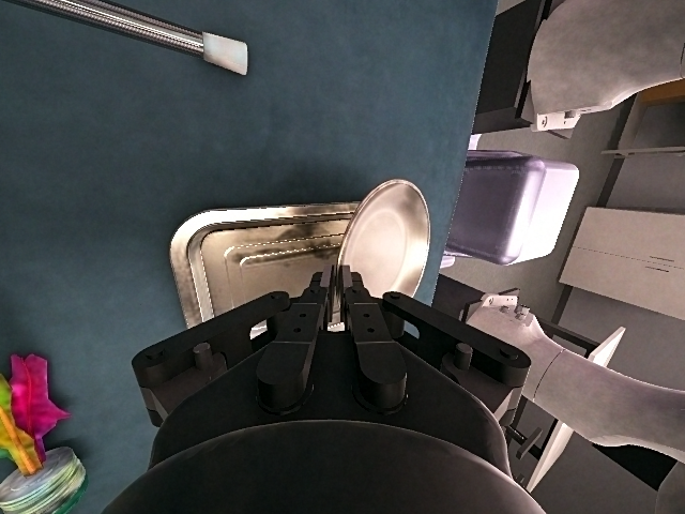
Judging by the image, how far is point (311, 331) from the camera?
0.077 meters

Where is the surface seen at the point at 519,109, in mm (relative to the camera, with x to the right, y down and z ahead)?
(278, -231, 364)

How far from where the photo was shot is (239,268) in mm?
224

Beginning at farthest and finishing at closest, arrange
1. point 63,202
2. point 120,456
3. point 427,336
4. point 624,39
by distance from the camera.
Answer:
point 624,39 > point 120,456 > point 63,202 > point 427,336

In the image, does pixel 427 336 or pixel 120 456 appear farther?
pixel 120 456

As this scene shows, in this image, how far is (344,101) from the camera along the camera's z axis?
0.228 m

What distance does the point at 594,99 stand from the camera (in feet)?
1.060

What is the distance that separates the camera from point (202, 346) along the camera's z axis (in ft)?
0.254

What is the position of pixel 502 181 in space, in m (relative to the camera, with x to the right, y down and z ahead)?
(0.304, -0.143, 0.441)

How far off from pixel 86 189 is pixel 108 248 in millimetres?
43

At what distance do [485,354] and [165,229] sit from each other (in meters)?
0.227

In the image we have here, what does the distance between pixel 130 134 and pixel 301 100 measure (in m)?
0.133

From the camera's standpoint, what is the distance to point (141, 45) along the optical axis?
0.153 m

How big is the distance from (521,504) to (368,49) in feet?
0.995

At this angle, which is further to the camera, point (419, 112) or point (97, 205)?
point (419, 112)

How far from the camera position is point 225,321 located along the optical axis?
9.1cm

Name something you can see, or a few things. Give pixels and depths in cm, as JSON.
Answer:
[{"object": "stick", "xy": [178, 36], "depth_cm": 14.8}]

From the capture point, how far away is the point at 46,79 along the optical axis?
13.8 centimetres
